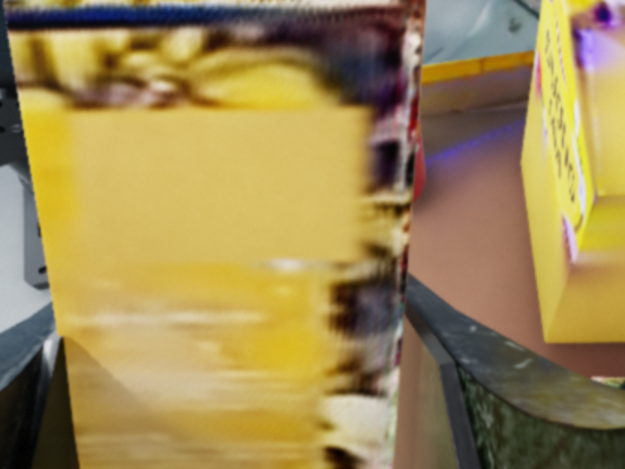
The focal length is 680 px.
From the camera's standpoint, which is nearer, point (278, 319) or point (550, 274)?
point (278, 319)

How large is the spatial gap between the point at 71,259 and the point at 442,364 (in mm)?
52

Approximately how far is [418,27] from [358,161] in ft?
0.058

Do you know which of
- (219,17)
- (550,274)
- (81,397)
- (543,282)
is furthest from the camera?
(543,282)

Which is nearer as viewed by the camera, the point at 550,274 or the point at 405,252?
the point at 405,252

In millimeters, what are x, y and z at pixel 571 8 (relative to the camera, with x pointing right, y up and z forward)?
(92, 81, 249)

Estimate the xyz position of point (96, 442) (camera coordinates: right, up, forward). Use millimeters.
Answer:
(-33, -32, 104)

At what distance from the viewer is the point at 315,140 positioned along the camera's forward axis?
3.37 inches

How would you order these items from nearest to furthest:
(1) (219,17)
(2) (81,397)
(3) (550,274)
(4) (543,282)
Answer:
(1) (219,17) → (2) (81,397) → (3) (550,274) → (4) (543,282)

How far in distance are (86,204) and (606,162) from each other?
18.3cm

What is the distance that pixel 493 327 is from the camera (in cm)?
37.3

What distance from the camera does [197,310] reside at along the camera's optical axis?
0.311 feet

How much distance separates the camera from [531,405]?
0.246 feet

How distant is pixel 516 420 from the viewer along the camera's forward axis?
7.4 centimetres

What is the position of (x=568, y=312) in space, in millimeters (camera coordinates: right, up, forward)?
(115, -35, 318)

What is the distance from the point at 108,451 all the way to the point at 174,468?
0.011 metres

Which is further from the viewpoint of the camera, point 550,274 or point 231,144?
point 550,274

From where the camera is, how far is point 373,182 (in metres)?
0.088

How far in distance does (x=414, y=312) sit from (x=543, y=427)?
45 mm

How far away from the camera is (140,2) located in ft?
0.253

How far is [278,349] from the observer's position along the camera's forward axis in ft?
0.323

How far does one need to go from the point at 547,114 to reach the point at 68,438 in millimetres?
255

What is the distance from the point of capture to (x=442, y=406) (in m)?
0.092
